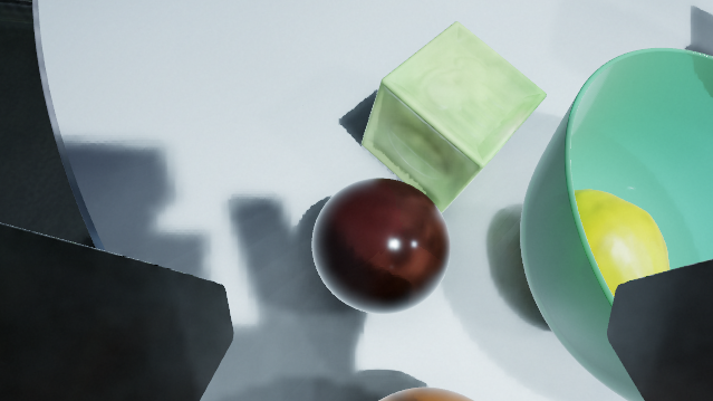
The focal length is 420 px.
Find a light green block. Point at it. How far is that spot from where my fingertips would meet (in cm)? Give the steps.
Where the fingertips would meet: pixel (420, 310), depth ≈ 7.5 cm
Light green block: pixel (439, 153), depth ≈ 17.9 cm
Forward = object depth - fingertip depth = 17.9 - 7.5 = 10.4 cm
Right of the fingertips ≈ 1.0 cm
Down from the fingertips ≈ -3.3 cm
Total distance = sqrt(forward^2 + right^2 + down^2) = sqrt(10.4^2 + 1.0^2 + (-3.3)^2) = 11.0 cm
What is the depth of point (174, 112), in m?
0.197
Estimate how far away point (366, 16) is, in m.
0.254
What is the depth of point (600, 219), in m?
0.160
